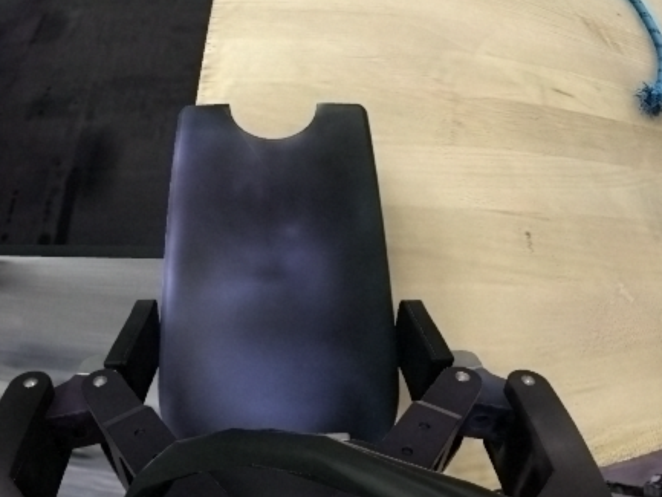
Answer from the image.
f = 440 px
Operator: Please report the up or down distance, in the wrist camera image, between the gripper's pointing line and the blue rope at (655, 104). I need it in mm.
Robot: up: 94
Operator: How far in front of the tool tip does the blue rope at (655, 104) sit along the approach axis, ignoring sideways offset, in mm?
Robot: 144
Operator: Test item: indicate whether the blue rope at (655, 104) is located left or right of the gripper.
Robot: right
